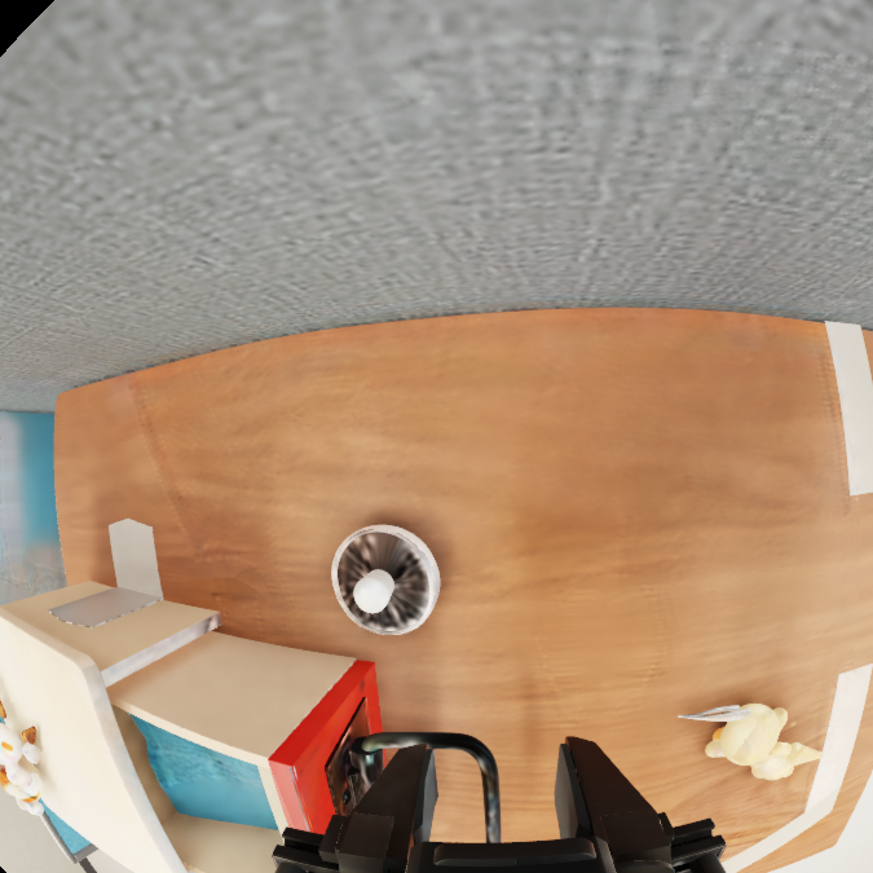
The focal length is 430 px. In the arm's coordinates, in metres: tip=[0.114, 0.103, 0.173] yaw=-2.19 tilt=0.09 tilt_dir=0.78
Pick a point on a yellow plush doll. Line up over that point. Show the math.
Yellow plush doll: at (745, 748)
Where the gripper would land: (506, 653)
Error right in the image ~ 0.117 m
Error up in the image ~ -0.048 m
Image right, in the arm's axes = (cos(yaw), sin(yaw)) = (cos(-2.19), sin(-2.19)) = (-0.580, -0.814)
Image up, in the arm's axes = (-sin(yaw), cos(yaw)) = (0.814, -0.580)
Move = error right * image right + error up * image up = 0.117 * (-0.580, -0.814) + (-0.048) * (0.814, -0.580) = (-0.107, -0.067) m
Target = tip + move = (0.114, 0.103) + (-0.107, -0.067) = (0.007, 0.036) m
Length of the move = sqrt((-0.107)**2 + (-0.067)**2) = 0.126 m
Lined up already (within 0.02 m)? 0.126 >= 0.02, so no
